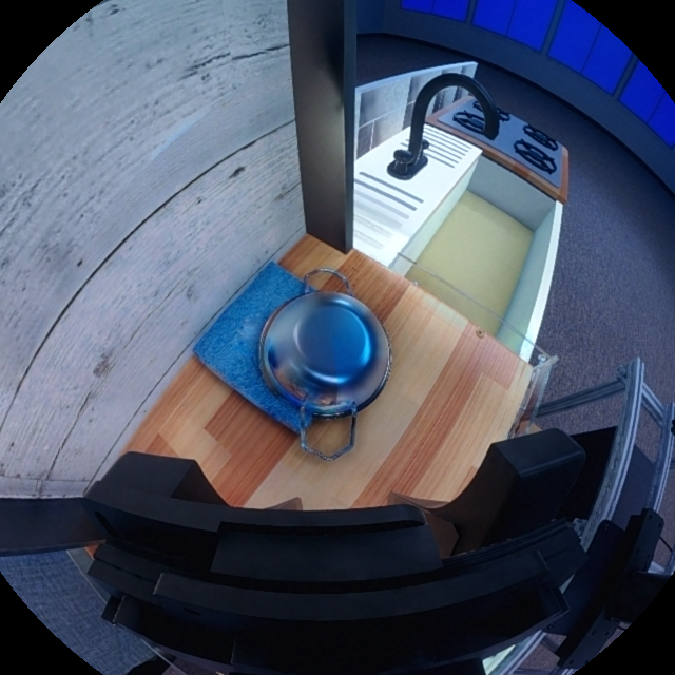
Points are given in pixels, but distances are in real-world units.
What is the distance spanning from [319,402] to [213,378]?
88 millimetres

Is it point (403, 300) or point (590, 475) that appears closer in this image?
point (403, 300)

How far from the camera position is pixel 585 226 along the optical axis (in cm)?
105.8

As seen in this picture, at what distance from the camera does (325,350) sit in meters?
0.173

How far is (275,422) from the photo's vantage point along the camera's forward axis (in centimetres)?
19.0

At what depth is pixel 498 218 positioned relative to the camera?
40.0cm

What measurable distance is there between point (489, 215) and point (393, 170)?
0.224 metres

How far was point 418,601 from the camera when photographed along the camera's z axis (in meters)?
0.020

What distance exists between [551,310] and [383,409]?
1.002m

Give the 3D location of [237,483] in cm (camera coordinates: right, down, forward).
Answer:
(-7.0, 10.3, 17.2)

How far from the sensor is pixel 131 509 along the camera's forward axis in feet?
0.098

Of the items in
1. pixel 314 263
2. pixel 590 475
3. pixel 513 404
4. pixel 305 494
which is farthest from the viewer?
pixel 590 475

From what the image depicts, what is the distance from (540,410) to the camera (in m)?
0.443

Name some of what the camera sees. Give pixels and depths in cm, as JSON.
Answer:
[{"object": "blue folded cloth", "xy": [247, 319], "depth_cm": 21.0}, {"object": "silver metal cookware", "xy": [328, 353], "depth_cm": 17.3}]

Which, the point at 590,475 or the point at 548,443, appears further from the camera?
the point at 590,475

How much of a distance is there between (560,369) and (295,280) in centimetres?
96.4

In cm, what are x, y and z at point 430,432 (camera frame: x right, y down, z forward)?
(6.7, 6.9, 18.8)

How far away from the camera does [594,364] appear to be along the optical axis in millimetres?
757
